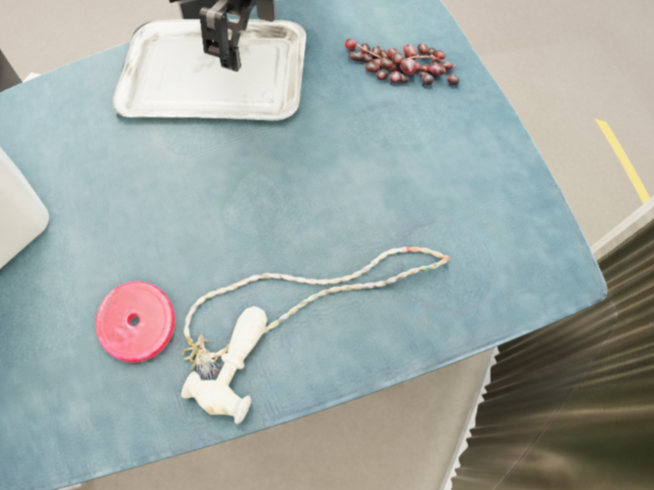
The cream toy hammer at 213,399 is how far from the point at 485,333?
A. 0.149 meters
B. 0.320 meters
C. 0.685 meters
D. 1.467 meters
B

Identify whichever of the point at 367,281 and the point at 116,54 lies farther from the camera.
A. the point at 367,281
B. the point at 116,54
B

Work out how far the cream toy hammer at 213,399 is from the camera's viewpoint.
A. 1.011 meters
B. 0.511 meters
B

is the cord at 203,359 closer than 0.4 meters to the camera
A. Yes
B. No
B

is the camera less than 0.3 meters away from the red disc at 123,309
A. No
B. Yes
A

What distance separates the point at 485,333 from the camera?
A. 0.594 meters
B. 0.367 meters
A

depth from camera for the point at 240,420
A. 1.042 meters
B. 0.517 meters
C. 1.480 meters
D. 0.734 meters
B

